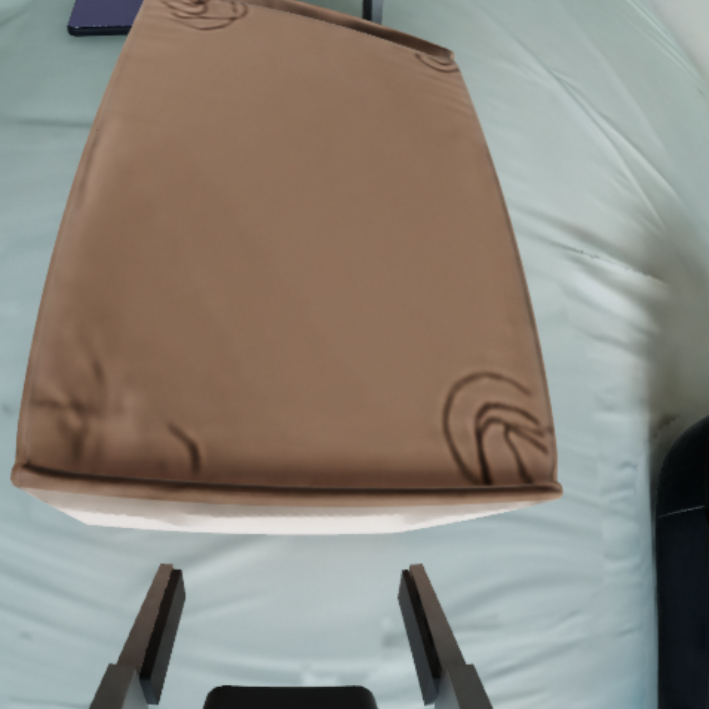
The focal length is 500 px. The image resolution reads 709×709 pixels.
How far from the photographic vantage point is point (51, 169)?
0.722 feet

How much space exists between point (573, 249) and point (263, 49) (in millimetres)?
268

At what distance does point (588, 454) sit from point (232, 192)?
262mm

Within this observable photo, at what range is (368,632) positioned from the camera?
20.4cm

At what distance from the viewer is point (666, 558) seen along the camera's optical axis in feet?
0.868

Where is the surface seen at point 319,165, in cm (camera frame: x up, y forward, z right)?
(5.7, 14.5, -1.0)

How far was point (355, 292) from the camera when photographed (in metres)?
0.131

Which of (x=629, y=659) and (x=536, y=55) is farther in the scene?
(x=536, y=55)

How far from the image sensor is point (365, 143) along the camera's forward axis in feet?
0.513

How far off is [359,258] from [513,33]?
498 millimetres

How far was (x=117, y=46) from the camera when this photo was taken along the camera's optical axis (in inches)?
10.42

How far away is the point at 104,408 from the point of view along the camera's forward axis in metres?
0.097

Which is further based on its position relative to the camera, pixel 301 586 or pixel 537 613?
pixel 537 613

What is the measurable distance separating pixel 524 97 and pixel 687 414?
309 mm

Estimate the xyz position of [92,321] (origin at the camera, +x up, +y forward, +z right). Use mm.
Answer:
(8, 103, -59)

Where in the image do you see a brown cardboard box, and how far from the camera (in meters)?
(399,380), 0.126 meters

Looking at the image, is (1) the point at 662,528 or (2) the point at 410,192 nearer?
(2) the point at 410,192

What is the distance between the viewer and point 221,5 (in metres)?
0.163
